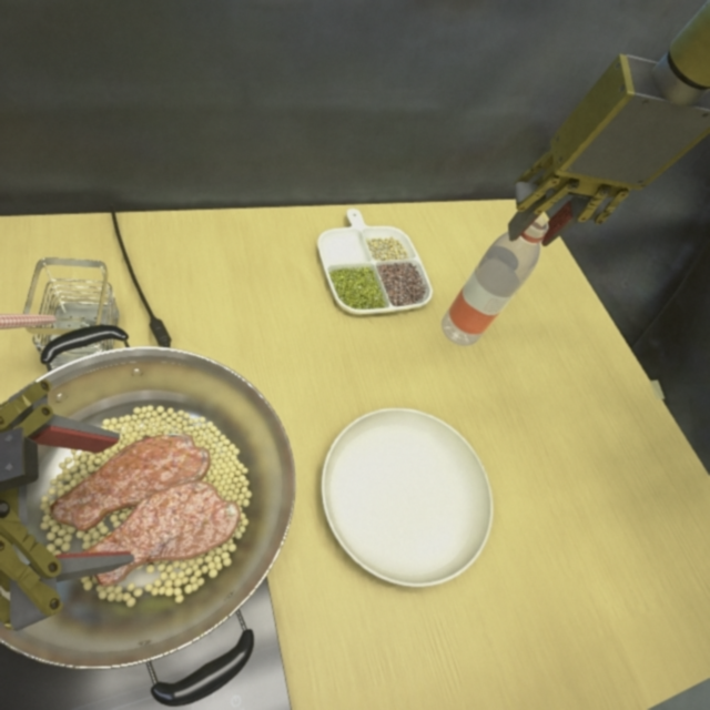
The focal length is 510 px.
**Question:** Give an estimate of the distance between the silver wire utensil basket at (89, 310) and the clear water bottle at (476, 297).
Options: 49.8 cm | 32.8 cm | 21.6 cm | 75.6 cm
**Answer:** 49.8 cm

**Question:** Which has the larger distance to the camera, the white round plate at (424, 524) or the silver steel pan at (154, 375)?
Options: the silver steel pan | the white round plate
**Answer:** the white round plate

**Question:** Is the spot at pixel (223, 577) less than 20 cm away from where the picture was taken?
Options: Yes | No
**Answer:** No

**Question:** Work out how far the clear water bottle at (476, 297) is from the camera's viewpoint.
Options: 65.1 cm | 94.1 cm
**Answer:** 65.1 cm

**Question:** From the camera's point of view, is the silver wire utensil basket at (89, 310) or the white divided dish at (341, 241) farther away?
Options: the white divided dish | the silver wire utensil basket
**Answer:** the white divided dish

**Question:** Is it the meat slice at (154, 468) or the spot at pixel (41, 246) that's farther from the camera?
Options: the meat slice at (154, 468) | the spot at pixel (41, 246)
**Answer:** the spot at pixel (41, 246)

